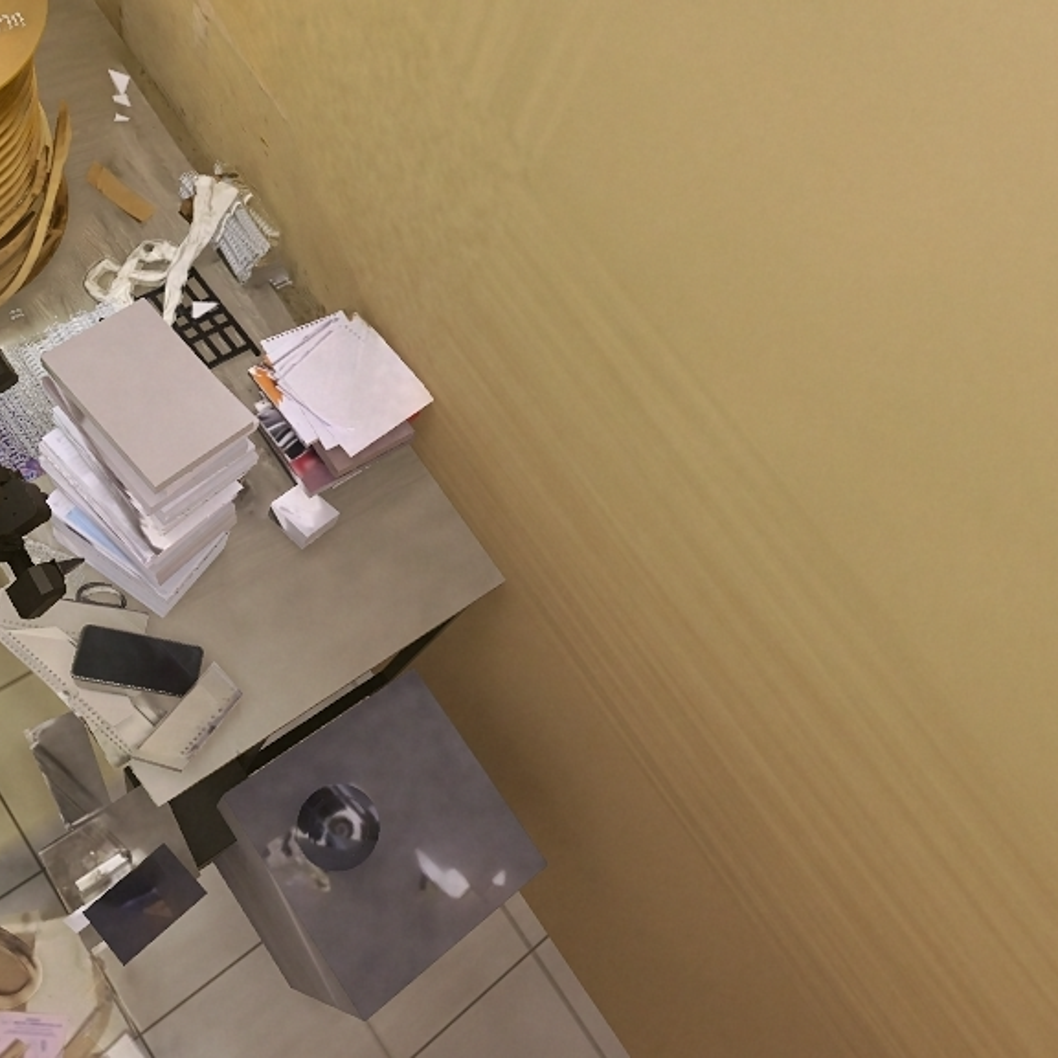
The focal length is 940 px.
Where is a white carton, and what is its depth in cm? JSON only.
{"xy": [292, 515], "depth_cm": 145.0}
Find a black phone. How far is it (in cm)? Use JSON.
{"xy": [116, 662], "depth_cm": 132.0}
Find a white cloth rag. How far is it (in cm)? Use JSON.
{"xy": [201, 228], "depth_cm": 157.9}
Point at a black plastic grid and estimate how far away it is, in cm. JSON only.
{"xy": [217, 326], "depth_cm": 159.0}
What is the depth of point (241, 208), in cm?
157.9
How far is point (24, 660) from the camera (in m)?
1.305
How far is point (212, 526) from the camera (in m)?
1.252
